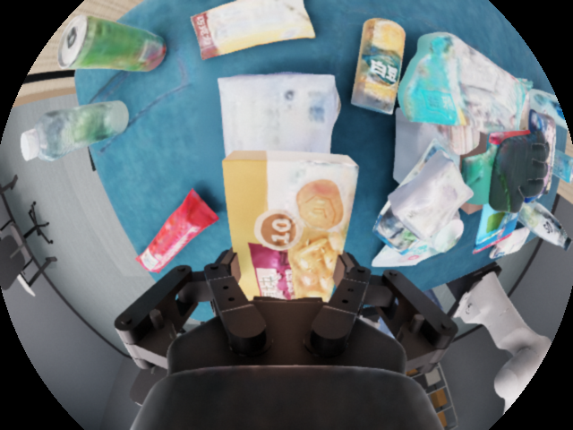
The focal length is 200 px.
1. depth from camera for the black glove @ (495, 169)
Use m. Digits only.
0.15
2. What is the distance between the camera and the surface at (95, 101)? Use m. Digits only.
0.20
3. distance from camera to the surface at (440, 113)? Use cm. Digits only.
15
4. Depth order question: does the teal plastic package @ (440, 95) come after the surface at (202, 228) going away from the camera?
no
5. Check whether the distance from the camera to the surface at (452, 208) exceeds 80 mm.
yes
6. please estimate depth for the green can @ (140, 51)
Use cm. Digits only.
13
